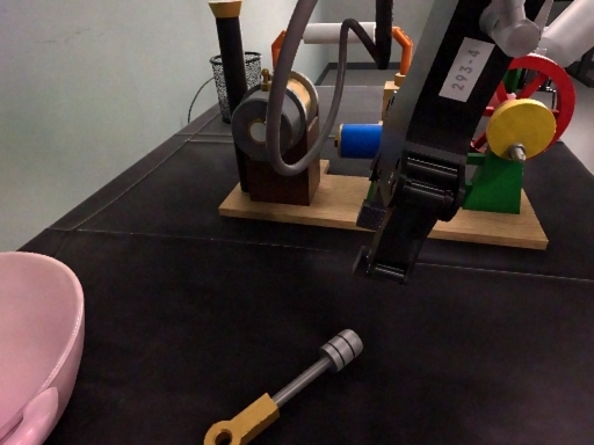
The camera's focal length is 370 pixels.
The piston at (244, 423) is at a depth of 20.5 centimetres.
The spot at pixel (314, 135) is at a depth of 38.0 centimetres.
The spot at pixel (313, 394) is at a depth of 23.0 centimetres.
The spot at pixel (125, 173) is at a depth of 51.0 centimetres.
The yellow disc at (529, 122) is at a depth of 29.4 centimetres.
